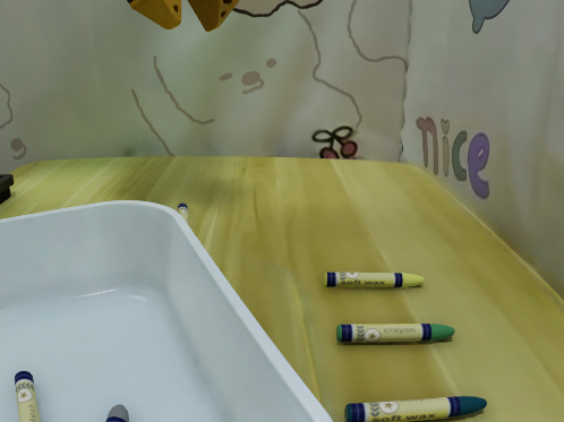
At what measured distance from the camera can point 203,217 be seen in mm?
397

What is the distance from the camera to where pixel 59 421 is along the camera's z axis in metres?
0.163

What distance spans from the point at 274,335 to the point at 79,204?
0.944 ft

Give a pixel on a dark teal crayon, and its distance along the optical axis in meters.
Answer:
(392, 415), 0.175 meters

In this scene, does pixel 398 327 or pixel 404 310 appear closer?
pixel 398 327

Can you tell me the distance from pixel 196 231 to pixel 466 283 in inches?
8.93

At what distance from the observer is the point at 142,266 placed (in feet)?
0.879

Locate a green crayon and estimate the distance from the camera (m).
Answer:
(392,333), 0.232 m

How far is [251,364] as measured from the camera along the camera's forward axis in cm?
14.7

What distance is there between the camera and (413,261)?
331mm

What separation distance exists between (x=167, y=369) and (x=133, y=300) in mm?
71

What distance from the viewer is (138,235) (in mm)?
263

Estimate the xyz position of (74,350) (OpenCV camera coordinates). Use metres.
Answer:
(-0.116, 0.075, 0.211)

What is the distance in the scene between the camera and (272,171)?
1.782 ft

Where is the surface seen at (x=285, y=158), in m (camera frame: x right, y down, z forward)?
(0.005, -0.073, 0.603)

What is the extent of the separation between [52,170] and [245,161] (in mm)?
270

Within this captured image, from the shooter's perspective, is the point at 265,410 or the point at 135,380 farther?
the point at 135,380

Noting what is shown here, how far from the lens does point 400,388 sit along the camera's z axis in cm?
20.1

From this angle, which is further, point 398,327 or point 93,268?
point 93,268
